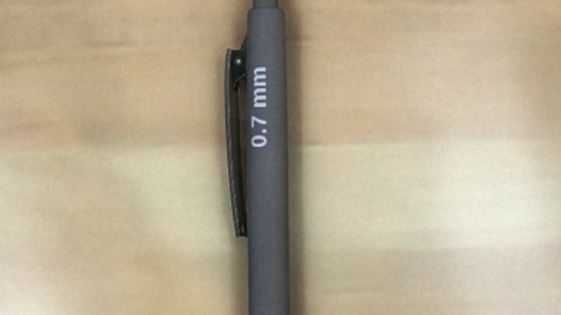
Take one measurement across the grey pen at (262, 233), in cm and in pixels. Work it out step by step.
Real size: about 1.3 cm
Edges: (235, 234), (289, 233)
Apparent size = sqrt((289 - 235)^2 + (234 - 233)^2) = 54 px
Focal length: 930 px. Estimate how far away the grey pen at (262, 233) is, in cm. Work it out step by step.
Distance = focal length * real size / apparent size = 930 * 1.3 / 54 = 22.4 cm
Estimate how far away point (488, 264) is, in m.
0.225
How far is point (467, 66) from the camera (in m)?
0.226
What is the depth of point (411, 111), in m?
0.227
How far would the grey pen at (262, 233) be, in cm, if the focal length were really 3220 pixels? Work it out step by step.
Distance = focal length * real size / apparent size = 3220 * 1.3 / 54 = 77.5 cm
